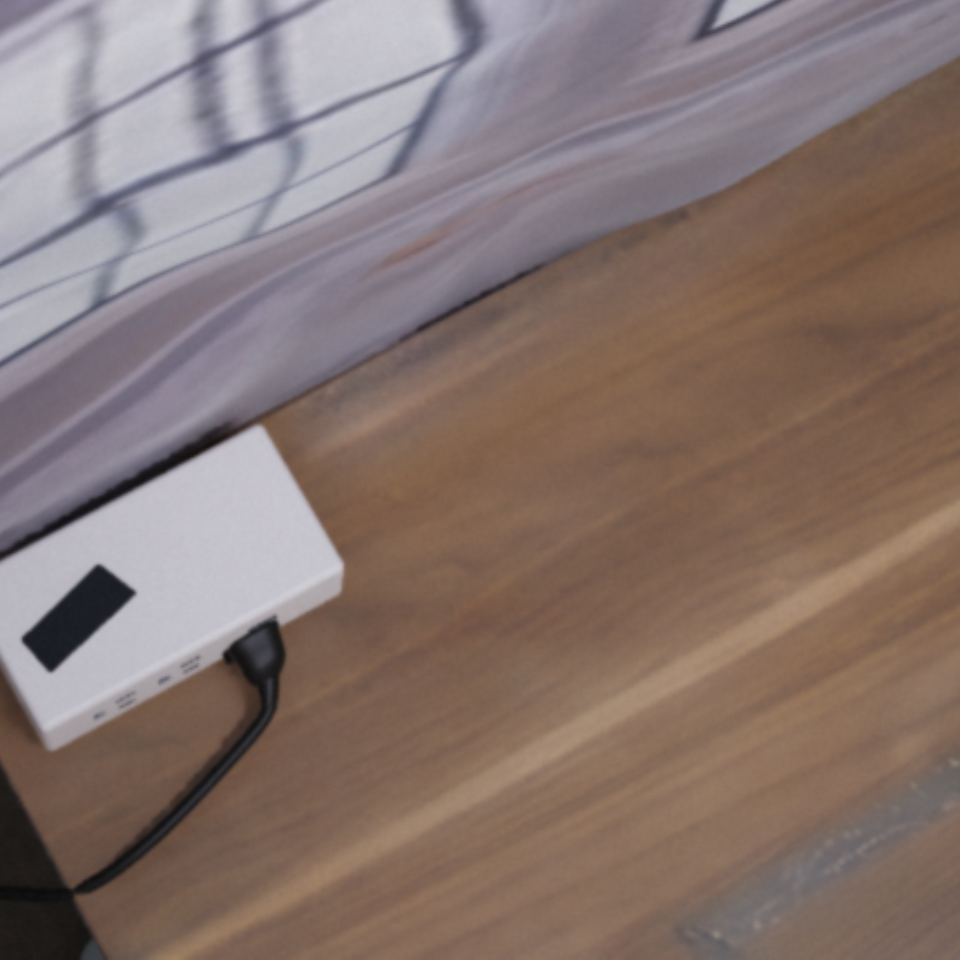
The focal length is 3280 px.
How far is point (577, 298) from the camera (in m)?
1.425
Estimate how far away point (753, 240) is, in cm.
144.0
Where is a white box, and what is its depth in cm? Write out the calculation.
Position in the image: (152, 565)
Opposite edges: (1, 669), (307, 501)
Size in pixels = sqrt((307 - 1)**2 + (669 - 501)**2) = 349 px
Actual size ~ 14.0 cm
Distance = focal length * actual size / size in pixels = 3280 * 14.0 / 349 = 131.6 cm
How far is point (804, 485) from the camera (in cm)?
141.0
